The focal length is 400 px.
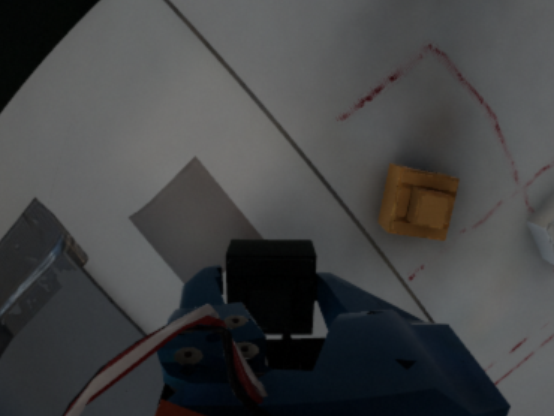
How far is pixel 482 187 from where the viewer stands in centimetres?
20.1

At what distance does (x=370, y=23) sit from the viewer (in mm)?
182

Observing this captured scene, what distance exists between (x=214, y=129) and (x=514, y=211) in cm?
17.5

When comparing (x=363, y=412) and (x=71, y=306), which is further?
(x=71, y=306)

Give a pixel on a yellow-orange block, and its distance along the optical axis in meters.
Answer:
(405,201), 0.180 meters

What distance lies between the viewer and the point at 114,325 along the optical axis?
0.21 m

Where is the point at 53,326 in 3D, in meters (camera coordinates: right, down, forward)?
(-0.141, 0.076, 0.216)

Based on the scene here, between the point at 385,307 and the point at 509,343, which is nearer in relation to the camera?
the point at 385,307

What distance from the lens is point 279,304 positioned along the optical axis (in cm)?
12.9

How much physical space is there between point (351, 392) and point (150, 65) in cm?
18.2

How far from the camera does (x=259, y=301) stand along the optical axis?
12.8cm

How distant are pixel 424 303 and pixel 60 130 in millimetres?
228

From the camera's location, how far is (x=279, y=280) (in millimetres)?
135

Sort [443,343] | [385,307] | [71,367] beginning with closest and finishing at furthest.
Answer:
[443,343] < [385,307] < [71,367]

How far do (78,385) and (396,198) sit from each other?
231 millimetres

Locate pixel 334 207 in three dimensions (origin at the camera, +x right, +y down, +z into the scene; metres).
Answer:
(0.030, 0.000, 0.203)

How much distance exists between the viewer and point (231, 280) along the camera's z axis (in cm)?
13.8

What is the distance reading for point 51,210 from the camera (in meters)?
0.20
